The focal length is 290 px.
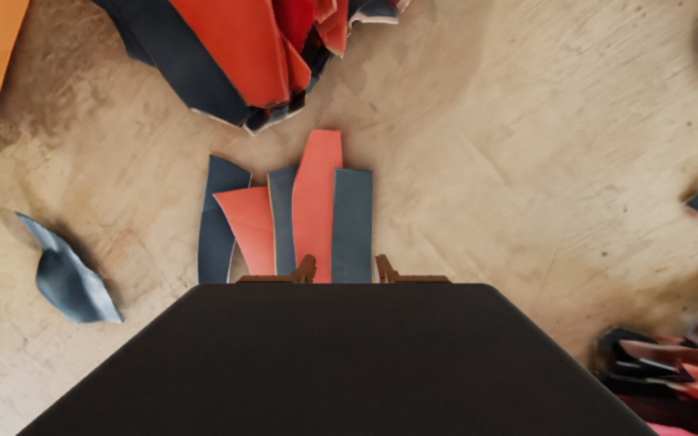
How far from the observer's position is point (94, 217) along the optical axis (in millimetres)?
235

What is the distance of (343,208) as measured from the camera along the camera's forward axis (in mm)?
200

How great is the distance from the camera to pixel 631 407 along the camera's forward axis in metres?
0.185

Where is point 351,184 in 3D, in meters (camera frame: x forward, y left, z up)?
(0.195, -0.002, 0.023)

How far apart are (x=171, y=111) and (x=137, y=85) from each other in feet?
0.095

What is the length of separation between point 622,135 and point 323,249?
0.666 ft

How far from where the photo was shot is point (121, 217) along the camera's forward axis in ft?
0.762

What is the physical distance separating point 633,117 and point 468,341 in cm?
18.8

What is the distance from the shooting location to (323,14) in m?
0.137

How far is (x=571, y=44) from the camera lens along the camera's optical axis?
168 millimetres

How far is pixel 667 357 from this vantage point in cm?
18.0

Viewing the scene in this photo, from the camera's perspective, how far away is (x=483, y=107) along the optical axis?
0.594 feet

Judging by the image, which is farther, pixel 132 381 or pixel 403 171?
pixel 403 171

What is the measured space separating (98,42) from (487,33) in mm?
260

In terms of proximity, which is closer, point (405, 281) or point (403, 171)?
point (405, 281)

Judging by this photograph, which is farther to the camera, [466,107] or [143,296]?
[143,296]

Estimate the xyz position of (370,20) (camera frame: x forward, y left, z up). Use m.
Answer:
(0.134, -0.010, 0.092)
